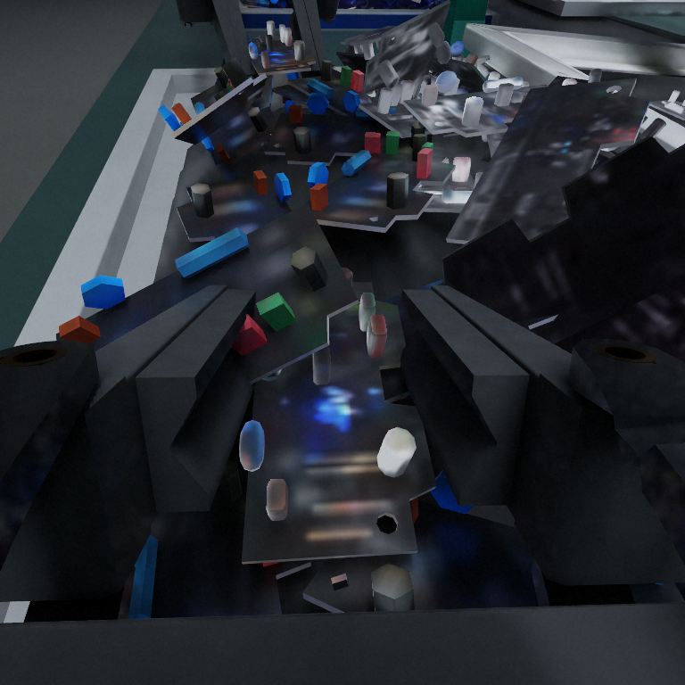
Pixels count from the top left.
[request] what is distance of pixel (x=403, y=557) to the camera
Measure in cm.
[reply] 9 centimeters.
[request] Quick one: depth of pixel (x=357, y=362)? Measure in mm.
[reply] 111 millimeters.
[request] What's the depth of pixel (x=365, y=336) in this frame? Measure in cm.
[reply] 12 centimeters.
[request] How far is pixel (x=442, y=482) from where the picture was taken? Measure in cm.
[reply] 9 centimeters.
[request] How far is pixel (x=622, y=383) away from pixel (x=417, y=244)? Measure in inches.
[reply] 6 inches.
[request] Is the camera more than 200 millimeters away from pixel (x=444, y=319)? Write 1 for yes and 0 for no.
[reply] 0
